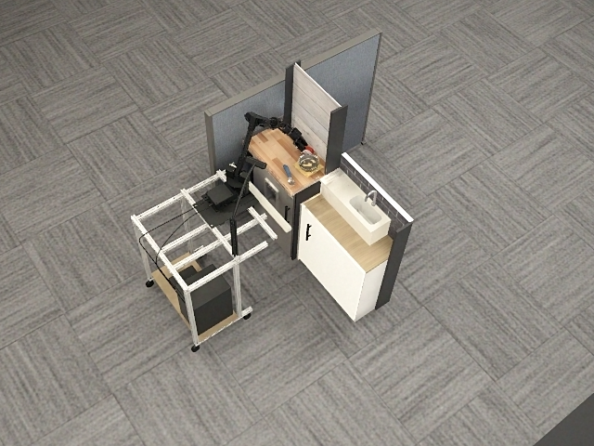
**Question:** how far away is the surface at x=298, y=137 from the camera in this shot
Measure in meters.
**Answer:** approximately 3.2 m

**Question:** how far away is the silver metal pot at pixel x=307, y=156 from the camera in this shot
Measure in meters.
**Answer:** approximately 3.3 m

**Question:** how far away is the surface at x=84, y=118 from the camera in this shot
Measure in meters.
**Answer:** approximately 4.2 m

**Question:** how far away is the surface at x=126, y=413 from the camera in this shot
Measure in meters.
**Answer:** approximately 3.1 m

**Question:** how far away is the surface at x=517, y=321 from the camera in this shot
Measure in meters.
**Answer:** approximately 3.5 m

**Question:** how far away is the surface at x=253, y=199 from the camera in this shot
Measure in meters.
**Answer:** approximately 3.1 m

**Question:** What's the distance from my viewpoint to the surface at x=279, y=123? Measure in meters.
**Answer:** approximately 3.2 m

